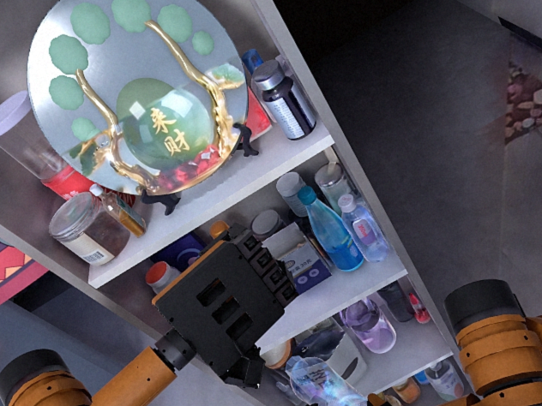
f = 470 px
Operator: narrower than 110 mm, the clear bottle at x=377, y=243?
a. Yes b. No
Robot: a. Yes
